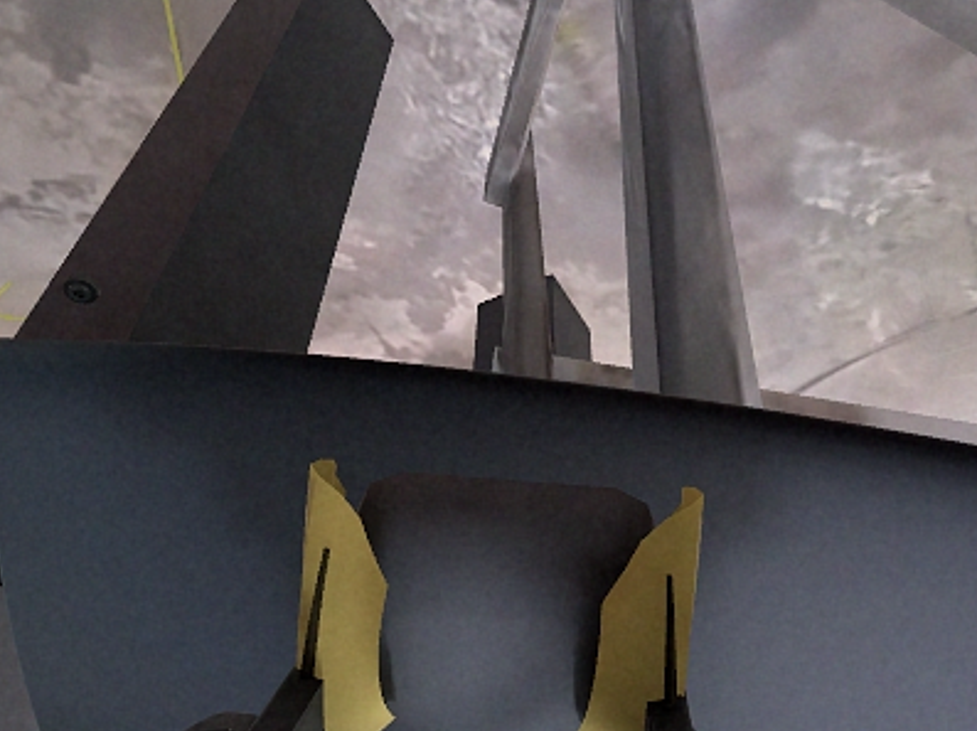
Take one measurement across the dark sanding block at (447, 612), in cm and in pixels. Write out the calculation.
Physical size ≈ 6.0 cm
Edges: (300, 601), (691, 631)
Size in the image = √((691 - 300)² + (631 - 601)²) = 392 px
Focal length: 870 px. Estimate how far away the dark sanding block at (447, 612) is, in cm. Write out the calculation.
Depth = focal length · physical size / size in the image = 870 · 6.0 / 392 = 13.3 cm
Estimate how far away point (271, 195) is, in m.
0.69
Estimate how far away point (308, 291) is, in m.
0.69
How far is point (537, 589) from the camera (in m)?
0.14
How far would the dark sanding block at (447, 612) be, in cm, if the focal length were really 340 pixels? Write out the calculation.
Depth = focal length · physical size / size in the image = 340 · 6.0 / 392 = 5.2 cm
